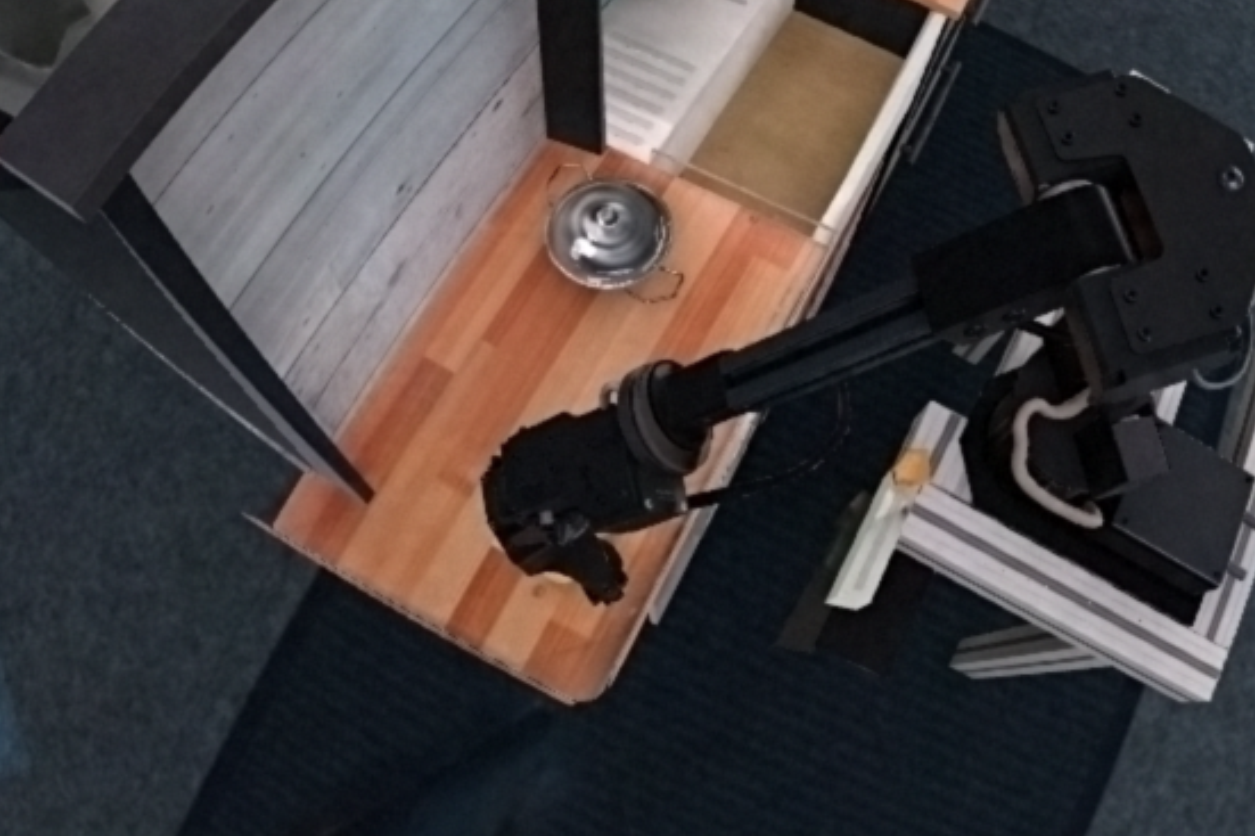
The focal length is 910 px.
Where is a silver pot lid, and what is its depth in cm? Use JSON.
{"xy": [595, 217], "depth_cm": 64.3}
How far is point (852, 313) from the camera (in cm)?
31.2
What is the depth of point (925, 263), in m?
0.294
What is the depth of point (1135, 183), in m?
0.258
